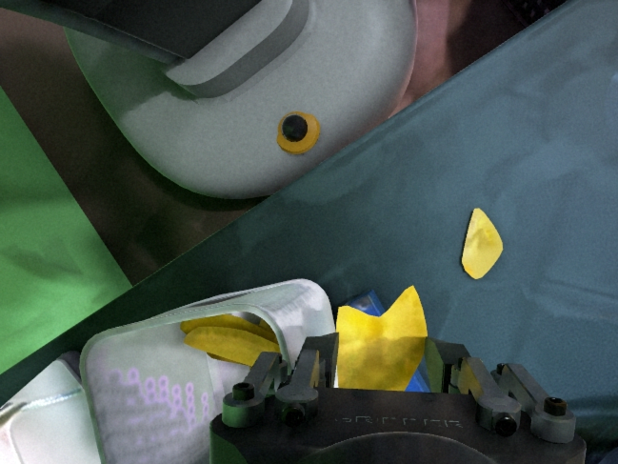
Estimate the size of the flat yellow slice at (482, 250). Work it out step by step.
Physical size ≈ 4.6 cm
Edges: (475, 279), (490, 220)
Size in pixels = √((490 - 475)² + (279 - 220)²) = 61 px
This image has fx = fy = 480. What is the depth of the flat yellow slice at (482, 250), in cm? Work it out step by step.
Distance = focal length × physical size / size in pixels = 480 × 4.6 / 61 = 36.2 cm
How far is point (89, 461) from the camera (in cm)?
41.4
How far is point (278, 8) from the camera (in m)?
0.655
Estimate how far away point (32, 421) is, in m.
0.415
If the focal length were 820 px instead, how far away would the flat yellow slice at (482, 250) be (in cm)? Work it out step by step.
Distance = focal length × physical size / size in pixels = 820 × 4.6 / 61 = 61.8 cm
